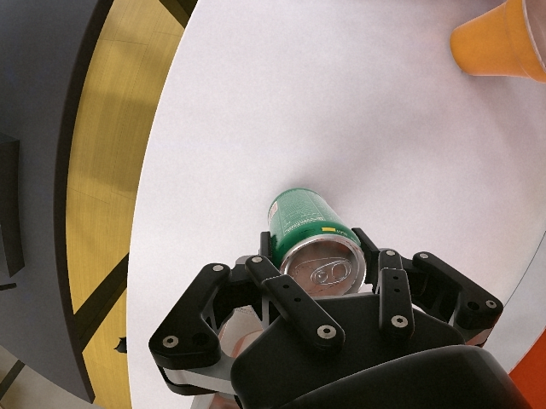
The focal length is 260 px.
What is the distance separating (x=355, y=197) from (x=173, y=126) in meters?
0.181

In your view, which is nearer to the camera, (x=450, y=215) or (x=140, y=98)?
(x=450, y=215)

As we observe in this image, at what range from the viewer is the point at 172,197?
0.230m

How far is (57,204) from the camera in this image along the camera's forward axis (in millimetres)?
235

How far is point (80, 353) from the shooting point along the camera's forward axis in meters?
0.337

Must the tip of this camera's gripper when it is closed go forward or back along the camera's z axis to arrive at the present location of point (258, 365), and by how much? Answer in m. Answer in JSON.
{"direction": "back", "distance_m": 0.107}

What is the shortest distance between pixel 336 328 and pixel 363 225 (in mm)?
189

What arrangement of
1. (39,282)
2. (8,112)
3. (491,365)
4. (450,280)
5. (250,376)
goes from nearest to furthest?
(491,365) → (250,376) → (450,280) → (8,112) → (39,282)

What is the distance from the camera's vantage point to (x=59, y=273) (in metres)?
0.261

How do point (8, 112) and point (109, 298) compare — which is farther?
point (109, 298)

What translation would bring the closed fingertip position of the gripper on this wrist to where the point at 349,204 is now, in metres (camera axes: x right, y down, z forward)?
(0.048, -0.025, 0.066)

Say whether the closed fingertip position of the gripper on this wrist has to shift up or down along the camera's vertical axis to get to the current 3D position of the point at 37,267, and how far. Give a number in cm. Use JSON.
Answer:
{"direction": "down", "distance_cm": 6.9}

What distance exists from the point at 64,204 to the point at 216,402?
55.1cm

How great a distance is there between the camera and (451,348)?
3.7cm

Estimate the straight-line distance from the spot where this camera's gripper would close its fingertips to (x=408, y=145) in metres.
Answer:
0.144

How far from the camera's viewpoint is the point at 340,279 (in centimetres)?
13.4

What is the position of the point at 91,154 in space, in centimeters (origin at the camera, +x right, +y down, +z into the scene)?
(-79.6, -21.9, 91.5)

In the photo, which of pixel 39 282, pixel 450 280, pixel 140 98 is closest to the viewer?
pixel 450 280

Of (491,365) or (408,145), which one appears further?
(408,145)

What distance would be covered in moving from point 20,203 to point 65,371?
1.289 ft

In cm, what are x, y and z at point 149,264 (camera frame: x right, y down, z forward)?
(-13.4, 6.6, 25.2)

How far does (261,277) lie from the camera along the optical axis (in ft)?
0.348

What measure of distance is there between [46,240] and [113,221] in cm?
88.6

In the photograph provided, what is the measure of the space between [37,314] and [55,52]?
41.6cm

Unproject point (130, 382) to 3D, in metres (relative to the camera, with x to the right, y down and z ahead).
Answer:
(-0.252, 0.316, 0.329)

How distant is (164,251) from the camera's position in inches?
9.74

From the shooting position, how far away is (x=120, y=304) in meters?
1.163
